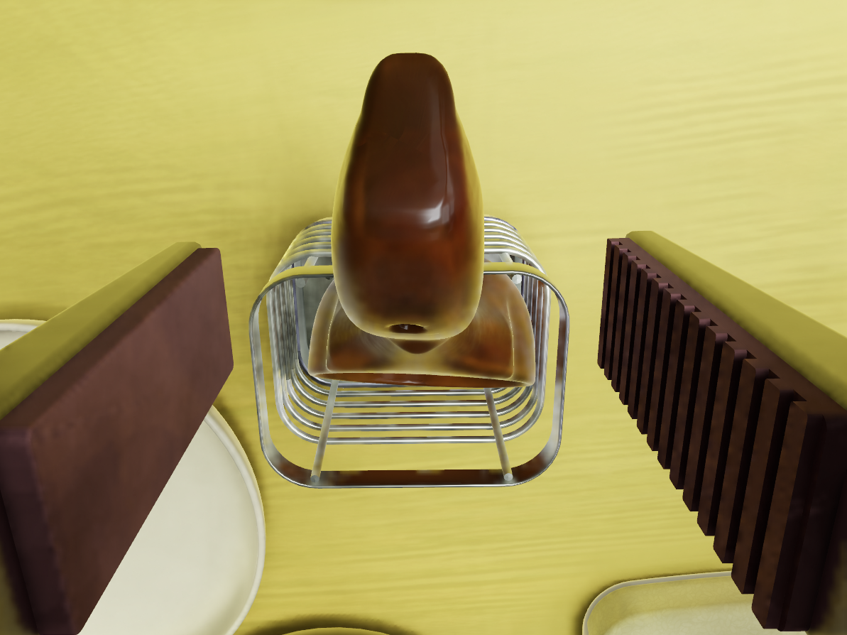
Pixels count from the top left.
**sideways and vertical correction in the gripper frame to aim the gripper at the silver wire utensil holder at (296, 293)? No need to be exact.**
5 cm to the left and 6 cm down

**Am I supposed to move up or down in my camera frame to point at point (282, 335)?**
Down

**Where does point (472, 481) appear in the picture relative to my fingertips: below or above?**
Below

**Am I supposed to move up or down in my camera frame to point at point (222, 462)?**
Down

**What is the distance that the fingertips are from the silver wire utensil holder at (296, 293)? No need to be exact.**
19 cm

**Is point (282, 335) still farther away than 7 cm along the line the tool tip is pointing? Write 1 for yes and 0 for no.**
1

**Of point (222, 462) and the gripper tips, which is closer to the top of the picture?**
The gripper tips

